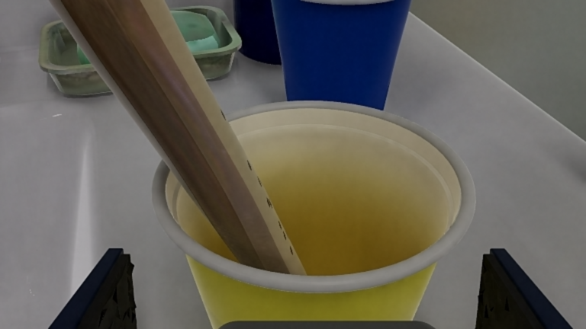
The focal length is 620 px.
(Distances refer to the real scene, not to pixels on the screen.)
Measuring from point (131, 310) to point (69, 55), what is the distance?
27.8 centimetres

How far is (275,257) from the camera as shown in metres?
0.130

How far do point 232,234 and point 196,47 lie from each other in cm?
25.3

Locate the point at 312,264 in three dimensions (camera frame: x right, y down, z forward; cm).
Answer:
(0.6, 3.2, 19.5)

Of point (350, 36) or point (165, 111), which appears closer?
point (165, 111)

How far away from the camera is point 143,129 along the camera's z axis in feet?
0.389

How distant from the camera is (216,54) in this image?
13.85 inches

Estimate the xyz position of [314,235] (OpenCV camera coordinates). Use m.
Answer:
(0.007, 0.022, 0.191)

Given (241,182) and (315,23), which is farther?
(315,23)

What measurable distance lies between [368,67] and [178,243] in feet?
0.586

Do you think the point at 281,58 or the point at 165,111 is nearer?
the point at 165,111

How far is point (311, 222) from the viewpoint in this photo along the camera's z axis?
18.9 centimetres

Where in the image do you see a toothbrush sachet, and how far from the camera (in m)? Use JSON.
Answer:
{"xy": [203, 135], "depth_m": 0.106}

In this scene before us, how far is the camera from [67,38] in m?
0.395

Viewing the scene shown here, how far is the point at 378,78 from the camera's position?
29.2cm

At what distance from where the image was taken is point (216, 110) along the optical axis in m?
0.106

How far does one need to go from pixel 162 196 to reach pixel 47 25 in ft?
0.964

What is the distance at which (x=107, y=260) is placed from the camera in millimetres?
149
